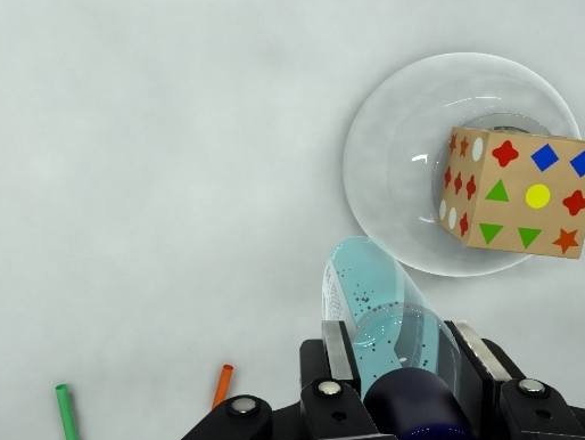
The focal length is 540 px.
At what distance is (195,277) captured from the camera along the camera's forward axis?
0.395 m

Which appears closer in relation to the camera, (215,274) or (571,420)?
(571,420)

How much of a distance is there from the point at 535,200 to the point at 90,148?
0.924ft

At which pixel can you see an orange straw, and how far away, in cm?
(224, 380), 40.4 cm

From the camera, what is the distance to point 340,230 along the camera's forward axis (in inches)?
15.31

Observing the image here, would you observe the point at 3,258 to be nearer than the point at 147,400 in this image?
Yes

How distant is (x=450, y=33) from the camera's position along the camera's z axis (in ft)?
1.182

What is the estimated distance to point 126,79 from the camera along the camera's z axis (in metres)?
0.363

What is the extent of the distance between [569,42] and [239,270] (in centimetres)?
27.4

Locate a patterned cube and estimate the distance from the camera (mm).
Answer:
(484, 180), 244 mm

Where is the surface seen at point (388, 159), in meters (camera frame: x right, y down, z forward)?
(0.056, -0.036, 0.317)

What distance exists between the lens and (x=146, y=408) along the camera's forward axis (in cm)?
41.7

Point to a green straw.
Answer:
(67,421)

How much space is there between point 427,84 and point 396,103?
2.0cm

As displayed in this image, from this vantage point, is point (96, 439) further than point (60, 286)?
Yes

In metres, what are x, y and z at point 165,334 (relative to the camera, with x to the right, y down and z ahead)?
(-0.094, 0.085, 0.404)

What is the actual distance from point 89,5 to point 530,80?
0.912ft

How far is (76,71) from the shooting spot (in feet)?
1.185

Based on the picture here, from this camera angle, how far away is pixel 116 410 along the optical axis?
1.368 ft

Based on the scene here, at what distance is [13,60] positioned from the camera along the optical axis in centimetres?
35.9
